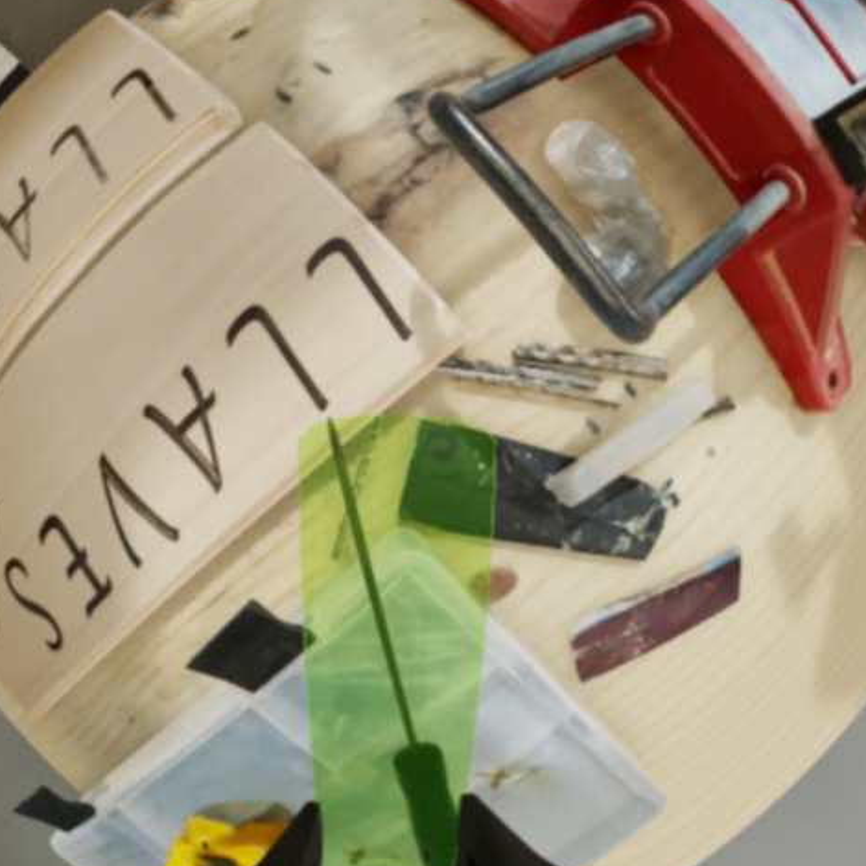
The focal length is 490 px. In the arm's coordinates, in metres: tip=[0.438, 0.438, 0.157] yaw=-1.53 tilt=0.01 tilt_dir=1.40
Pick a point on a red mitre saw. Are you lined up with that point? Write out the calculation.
Red mitre saw: at (721, 67)
Spot straight below the gripper: (385, 681)
Offset right in the image ≈ 0.122 m
Offset up in the image ≈ 0.227 m
Image right, in the arm's axes = (cos(yaw), sin(yaw)) = (cos(-1.53), sin(-1.53)) = (0.041, -0.999)
Image up, in the arm's axes = (-sin(yaw), cos(yaw)) = (0.999, 0.041)
Move = offset right · image right + offset up · image up = 0.122 · (0.041, -0.999) + 0.227 · (0.999, 0.041) = (0.232, -0.113) m
New position = tip + move = (0.438, 0.438) + (0.232, -0.113) = (0.670, 0.325) m
Distance to move = √(0.232² + (-0.113)²) = 0.258 m
Lined up (within 0.02 m)? 0.258 ≥ 0.02, so no
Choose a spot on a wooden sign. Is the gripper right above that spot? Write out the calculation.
Wooden sign: at (262, 332)
Spot straight below the gripper: (385, 681)
Offset right in the image ≈ -0.045 m
Offset up in the image ≈ 0.122 m
Image right, in the arm's axes = (cos(yaw), sin(yaw)) = (cos(-1.53), sin(-1.53)) = (0.041, -0.999)
Image up, in the arm's axes = (-sin(yaw), cos(yaw)) = (0.999, 0.041)
Move = offset right · image right + offset up · image up = -0.045 · (0.041, -0.999) + 0.122 · (0.999, 0.041) = (0.120, 0.050) m
New position = tip + move = (0.438, 0.438) + (0.120, 0.050) = (0.558, 0.488) m
Distance to move = √(0.120² + 0.050²) = 0.130 m
Lined up (within 0.02 m)? 0.130 ≥ 0.02, so no
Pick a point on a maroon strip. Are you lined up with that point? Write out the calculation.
Maroon strip: at (649, 625)
Spot straight below the gripper: (385, 681)
Offset right in the image ≈ 0.129 m
Offset up in the image ≈ -0.005 m, after correcting for the viewing angle (in raw pixels, the point is above the landing spot)
Image right, in the arm's axes = (cos(yaw), sin(yaw)) = (cos(-1.53), sin(-1.53)) = (0.041, -0.999)
Image up, in the arm's axes = (-sin(yaw), cos(yaw)) = (0.999, 0.041)
Move = offset right · image right + offset up · image up = 0.129 · (0.041, -0.999) + (-0.005) · (0.999, 0.041) = (0.000, -0.129) m
New position = tip + move = (0.438, 0.438) + (0.000, -0.129) = (0.438, 0.309) m
Distance to move = √(0.000² + (-0.129)²) = 0.129 m
Lined up (within 0.02 m)? 0.129 ≥ 0.02, so no
